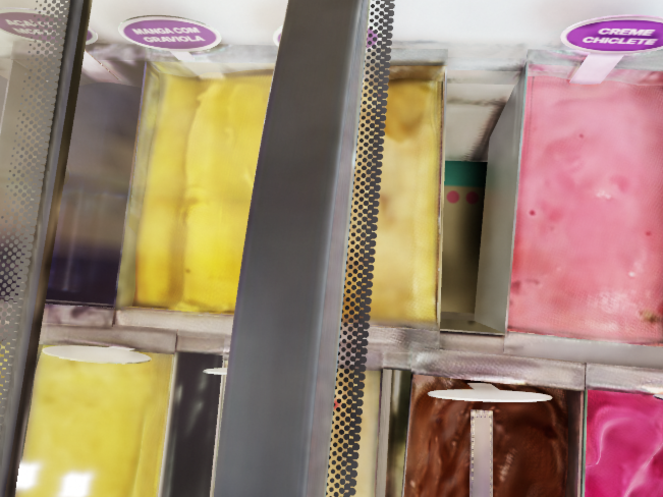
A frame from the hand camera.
Along the viewing direction, how far away is the spatula seen at <480, 440>?
Answer: 29.3 cm
Checking: how far is pixel <323, 212> from my camera right now?
Answer: 15.9 cm
At what distance from the camera does the pink gelato tub seen at <623, 128> appear?
Answer: 29.4 cm
Please tell me whether pixel <8, 470> or pixel <542, 240> is farther from the camera.
Answer: pixel <542, 240>
How far off is pixel <636, 149> from whoever took this picture?
Answer: 29.1 cm
What's the length of the vector from the spatula seen at <480, 440> to the pink gelato tub seen at <623, 128>?
Answer: 25.5 cm
Any idea how far pixel <402, 285> is from pixel <542, 240>?
Answer: 10.8 cm
